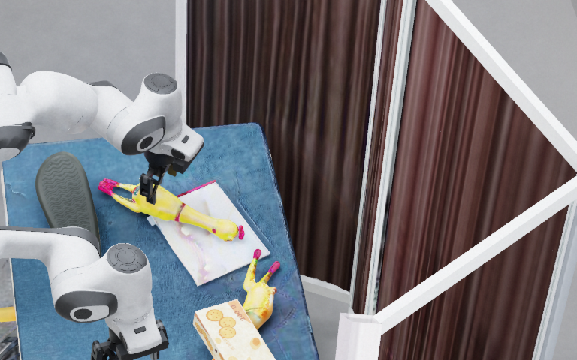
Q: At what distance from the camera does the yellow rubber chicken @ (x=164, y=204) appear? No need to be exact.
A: 4.4m
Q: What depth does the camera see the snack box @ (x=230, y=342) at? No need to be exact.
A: 4.1m
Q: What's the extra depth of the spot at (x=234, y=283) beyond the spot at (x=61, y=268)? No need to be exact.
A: 0.7m
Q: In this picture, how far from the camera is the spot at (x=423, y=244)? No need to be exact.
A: 3.9m
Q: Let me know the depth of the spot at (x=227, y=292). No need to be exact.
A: 4.3m
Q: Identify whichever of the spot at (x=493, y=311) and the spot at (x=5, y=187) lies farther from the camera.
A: the spot at (x=5, y=187)
